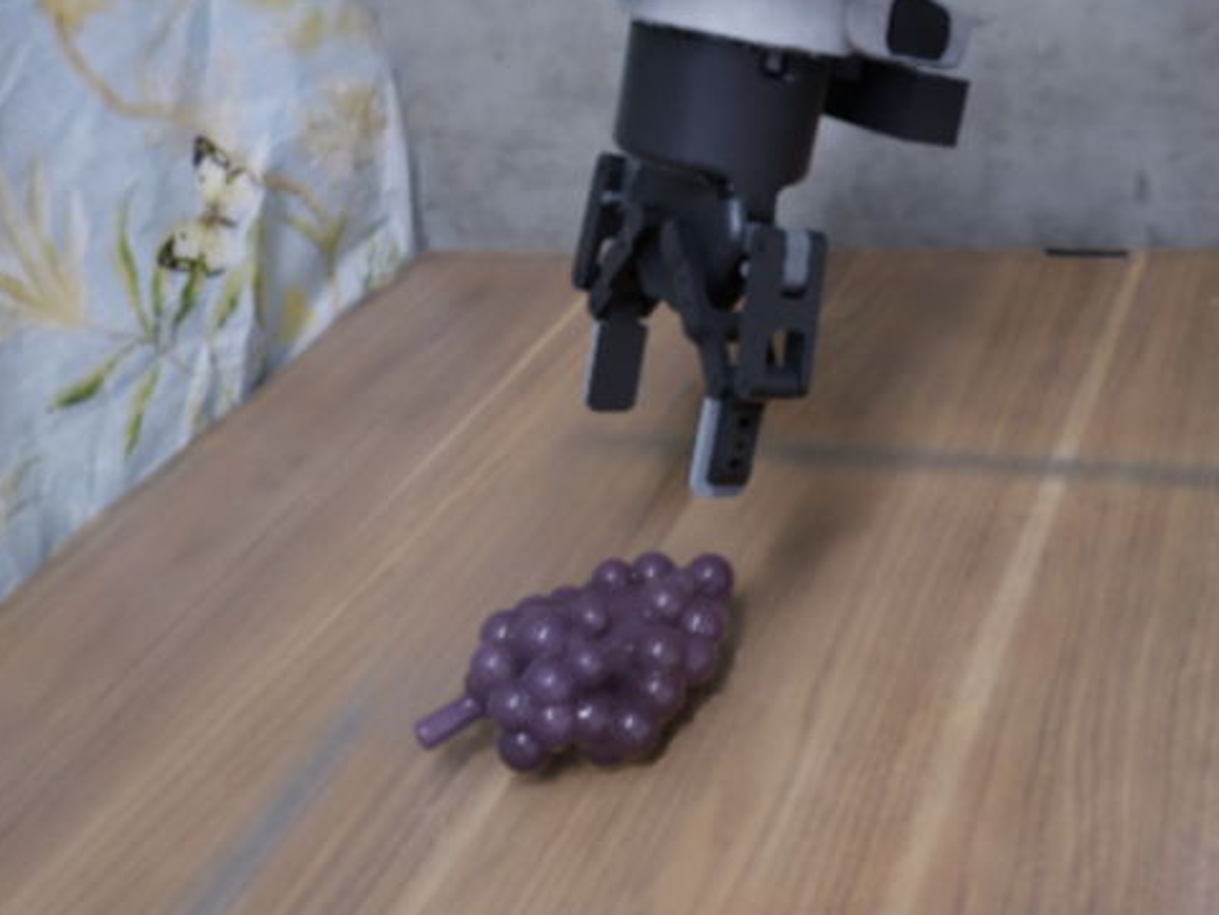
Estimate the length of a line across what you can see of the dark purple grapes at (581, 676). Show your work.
Real size ≈ 12.7 cm
Opposite edges: (426, 749), (723, 610)
Apparent size = sqrt((723 - 426)^2 + (749 - 610)^2) = 328 px
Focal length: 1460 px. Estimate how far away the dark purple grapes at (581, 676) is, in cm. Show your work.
Distance = focal length * real size / apparent size = 1460 * 12.7 / 328 = 56.5 cm
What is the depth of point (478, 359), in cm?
90.6
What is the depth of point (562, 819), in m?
0.56
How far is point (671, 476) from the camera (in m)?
0.75
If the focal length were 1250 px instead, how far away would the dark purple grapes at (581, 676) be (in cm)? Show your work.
Distance = focal length * real size / apparent size = 1250 * 12.7 / 328 = 48.4 cm
